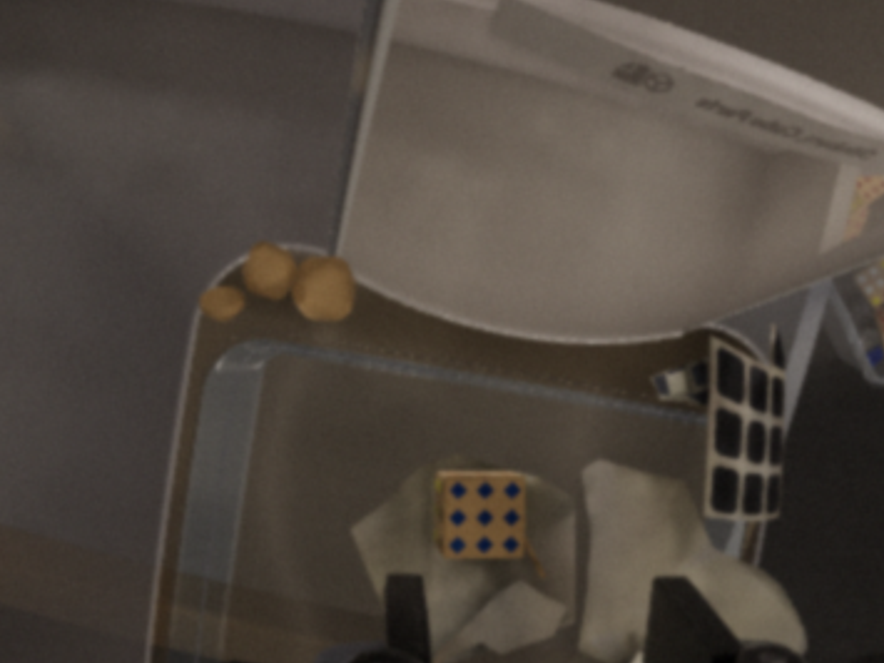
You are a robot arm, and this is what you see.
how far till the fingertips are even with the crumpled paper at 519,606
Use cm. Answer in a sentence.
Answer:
The remaining forward travel before the fingers are even with the crumpled paper at 519,606 is 13.1 cm.
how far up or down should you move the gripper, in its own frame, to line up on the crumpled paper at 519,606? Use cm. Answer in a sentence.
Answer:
The TCP, moving up or down in the gripper's own frame to center on the crumpled paper at 519,606, needs to go 5.9 cm down.
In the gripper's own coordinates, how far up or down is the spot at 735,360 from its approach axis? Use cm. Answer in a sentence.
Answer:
In the gripper frame, the vertical correction needed to align with the spot at 735,360 is 3.8 cm up.
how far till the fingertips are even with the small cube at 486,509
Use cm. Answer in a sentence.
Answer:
The remaining forward travel before the fingers are even with the small cube at 486,509 is 11.3 cm.
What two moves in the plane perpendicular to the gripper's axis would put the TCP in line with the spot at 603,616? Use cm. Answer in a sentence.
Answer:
To center the spot at 603,616 on the tool axis, the gripper moves 5.2 cm right and 6.6 cm down.
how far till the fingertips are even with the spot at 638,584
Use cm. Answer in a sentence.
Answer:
The remaining forward travel before the fingers are even with the spot at 638,584 is 13.8 cm.
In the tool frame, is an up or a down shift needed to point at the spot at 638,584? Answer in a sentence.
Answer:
For pointing at the spot at 638,584, the required vertical shift in the end effector's frame is down.
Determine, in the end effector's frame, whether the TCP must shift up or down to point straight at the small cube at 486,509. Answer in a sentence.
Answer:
In the gripper frame, the vertical direction toward the small cube at 486,509 is down.
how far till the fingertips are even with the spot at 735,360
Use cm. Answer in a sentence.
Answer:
The remaining forward travel before the fingers are even with the spot at 735,360 is 12.3 cm.
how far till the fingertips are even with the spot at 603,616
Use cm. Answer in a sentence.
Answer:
The remaining forward travel before the fingers are even with the spot at 603,616 is 13.5 cm.
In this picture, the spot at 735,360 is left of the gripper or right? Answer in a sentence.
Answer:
For alignment with the spot at 735,360, the direction of travel is right.
